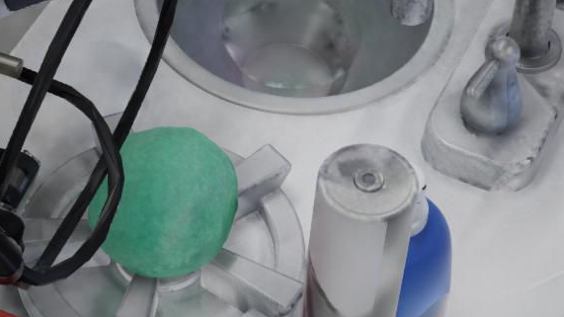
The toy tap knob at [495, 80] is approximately 0.03 m in width.
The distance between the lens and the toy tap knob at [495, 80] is 0.93 m.
